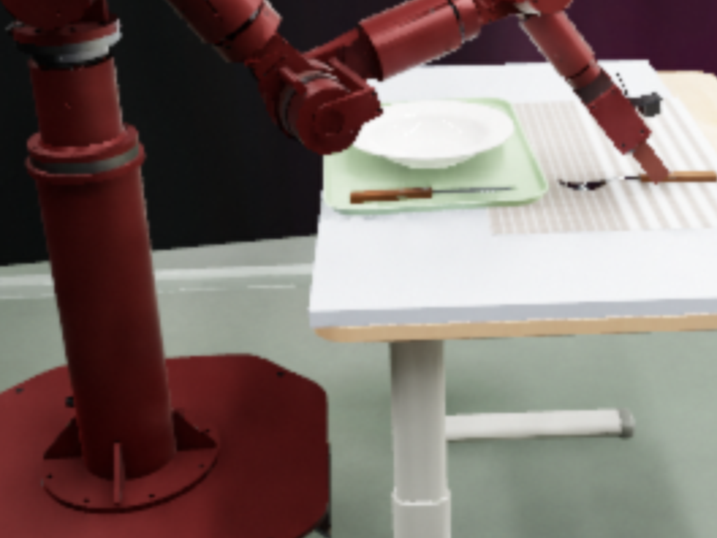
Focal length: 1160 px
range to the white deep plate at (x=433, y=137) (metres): 1.53
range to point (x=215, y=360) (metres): 1.95
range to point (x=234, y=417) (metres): 1.79
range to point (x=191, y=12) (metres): 1.04
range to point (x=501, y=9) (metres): 1.22
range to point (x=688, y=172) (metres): 1.38
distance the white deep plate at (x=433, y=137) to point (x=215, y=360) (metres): 0.63
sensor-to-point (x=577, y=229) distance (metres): 1.27
